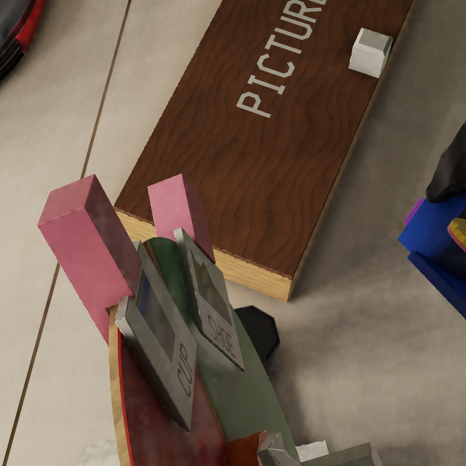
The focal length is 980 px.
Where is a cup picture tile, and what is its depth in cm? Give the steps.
Location: (118, 272)
Endpoints: (61, 187), (192, 409)
Size in the image = √((192 - 61)² + (409 - 187)²) = 258 px
Physical size ≈ 8.2 cm
Distance = focal length × physical size / size in the image = 980 × 8.2 / 258 = 31.1 cm
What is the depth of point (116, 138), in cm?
58.1
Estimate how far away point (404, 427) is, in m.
0.498
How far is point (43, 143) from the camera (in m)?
0.582
